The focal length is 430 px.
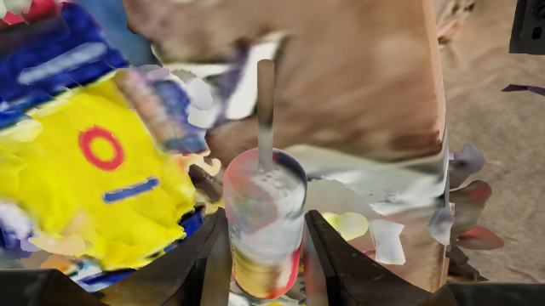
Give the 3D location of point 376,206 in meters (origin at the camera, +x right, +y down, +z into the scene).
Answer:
(0.055, 0.028, 0.224)

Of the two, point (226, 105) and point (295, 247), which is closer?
point (295, 247)

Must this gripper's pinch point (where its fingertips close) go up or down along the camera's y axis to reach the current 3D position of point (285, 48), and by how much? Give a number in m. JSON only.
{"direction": "up", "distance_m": 0.063}

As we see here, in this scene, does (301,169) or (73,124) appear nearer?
(301,169)

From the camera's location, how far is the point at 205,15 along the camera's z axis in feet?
0.608

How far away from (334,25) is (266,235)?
3.45 inches

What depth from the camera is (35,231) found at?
8.86 inches

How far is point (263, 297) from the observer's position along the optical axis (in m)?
0.150

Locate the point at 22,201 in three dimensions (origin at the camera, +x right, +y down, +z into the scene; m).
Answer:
(-0.122, 0.024, 0.208)

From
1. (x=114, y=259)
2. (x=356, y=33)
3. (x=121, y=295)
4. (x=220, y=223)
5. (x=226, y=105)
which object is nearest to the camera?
(x=121, y=295)

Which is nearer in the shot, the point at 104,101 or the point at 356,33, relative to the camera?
the point at 356,33

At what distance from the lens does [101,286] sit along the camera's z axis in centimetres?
25.1

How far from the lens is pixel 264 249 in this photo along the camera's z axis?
0.421 feet

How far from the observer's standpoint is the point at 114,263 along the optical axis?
24.2cm

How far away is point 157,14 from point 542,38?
10.60 inches

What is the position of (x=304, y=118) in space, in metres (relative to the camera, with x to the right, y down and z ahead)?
(0.015, -0.016, 0.203)

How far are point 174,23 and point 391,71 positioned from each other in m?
0.099

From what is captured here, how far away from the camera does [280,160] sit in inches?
4.87

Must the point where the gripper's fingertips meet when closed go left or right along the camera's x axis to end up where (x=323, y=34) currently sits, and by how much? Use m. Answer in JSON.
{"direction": "right", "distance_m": 0.022}

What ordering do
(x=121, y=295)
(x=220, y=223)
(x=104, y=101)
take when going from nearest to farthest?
(x=121, y=295)
(x=220, y=223)
(x=104, y=101)

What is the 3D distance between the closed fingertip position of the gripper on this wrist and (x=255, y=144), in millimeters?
90

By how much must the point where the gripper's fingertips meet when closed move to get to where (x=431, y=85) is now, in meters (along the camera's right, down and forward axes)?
(0.064, -0.044, 0.023)

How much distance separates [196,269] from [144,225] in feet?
0.517

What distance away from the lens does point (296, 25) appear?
0.560 feet

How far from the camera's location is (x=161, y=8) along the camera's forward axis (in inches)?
7.59

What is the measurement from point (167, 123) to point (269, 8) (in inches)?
3.35

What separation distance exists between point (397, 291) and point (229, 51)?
5.66 inches
